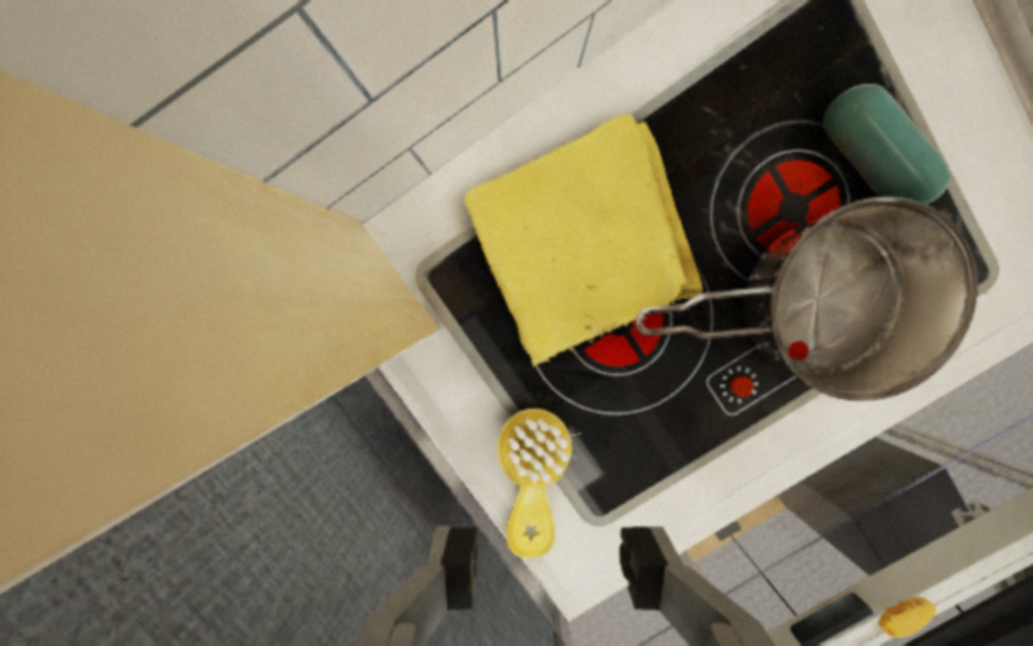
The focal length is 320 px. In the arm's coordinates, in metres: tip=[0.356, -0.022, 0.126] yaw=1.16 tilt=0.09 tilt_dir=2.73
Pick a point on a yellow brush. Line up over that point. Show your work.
Yellow brush: at (528, 464)
Where the gripper would land: (538, 457)
Offset right in the picture ≈ -0.005 m
Offset up in the picture ≈ -0.003 m
Picture right, in the arm's axes = (cos(yaw), sin(yaw)) = (cos(1.16), sin(1.16)) = (0.399, 0.917)
Picture up, in the arm's axes = (-sin(yaw), cos(yaw)) = (-0.917, 0.399)
Move = offset right × picture right + offset up × picture up = -0.005 × (0.399, 0.917) + (-0.003) × (-0.917, 0.399) = (0.001, -0.006) m
Goal = tip + move = (0.356, -0.022) + (0.001, -0.006) = (0.357, -0.028) m
Length of the move = √(0.001² + (-0.006)²) = 0.006 m
Already lined up (within 0.02 m)? 0.006 < 0.02, so yes
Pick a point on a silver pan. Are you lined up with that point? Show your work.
Silver pan: at (856, 297)
Where the gripper would land: (538, 457)
Offset right in the picture ≈ 0.179 m
Offset up in the picture ≈ 0.088 m
Picture right, in the arm's axes = (cos(yaw), sin(yaw)) = (cos(1.16), sin(1.16)) = (0.399, 0.917)
Picture up, in the arm's axes = (-sin(yaw), cos(yaw)) = (-0.917, 0.399)
Move = offset right × picture right + offset up × picture up = 0.179 × (0.399, 0.917) + 0.088 × (-0.917, 0.399) = (-0.009, 0.199) m
Goal = tip + move = (0.356, -0.022) + (-0.009, 0.199) = (0.347, 0.177) m
Length of the move = √((-0.009)² + 0.199²) = 0.199 m
Lined up (within 0.02 m)? 0.199 ≥ 0.02, so no
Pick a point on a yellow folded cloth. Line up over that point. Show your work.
Yellow folded cloth: at (628, 243)
Where the gripper would land: (538, 457)
Offset right in the picture ≈ 0.048 m
Offset up in the picture ≈ 0.117 m
Picture right, in the arm's axes = (cos(yaw), sin(yaw)) = (cos(1.16), sin(1.16)) = (0.399, 0.917)
Picture up, in the arm's axes = (-sin(yaw), cos(yaw)) = (-0.917, 0.399)
Move = offset right × picture right + offset up × picture up = 0.048 × (0.399, 0.917) + 0.117 × (-0.917, 0.399) = (-0.088, 0.091) m
Goal = tip + move = (0.356, -0.022) + (-0.088, 0.091) = (0.268, 0.069) m
Length of the move = √((-0.088)² + 0.091²) = 0.127 m
Already lined up (within 0.02 m)? 0.127 ≥ 0.02, so no
